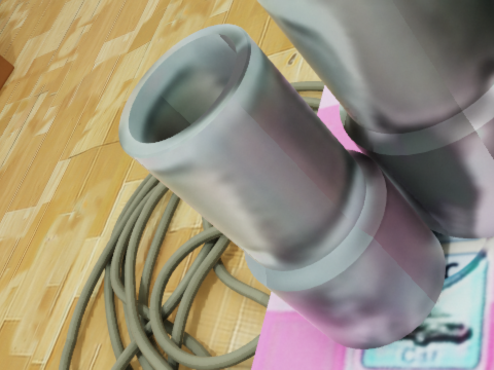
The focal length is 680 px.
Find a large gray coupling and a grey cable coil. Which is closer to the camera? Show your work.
Large gray coupling: pixel (315, 237), depth ≈ 16.0 cm
Grey cable coil: pixel (234, 357), depth ≈ 61.7 cm
Depths: 16.0 < 61.7
Answer: large gray coupling
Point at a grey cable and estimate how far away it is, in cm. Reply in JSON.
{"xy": [143, 336], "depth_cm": 70.4}
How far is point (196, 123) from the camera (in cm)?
13.5
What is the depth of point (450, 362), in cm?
17.5
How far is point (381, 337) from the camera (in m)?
0.185
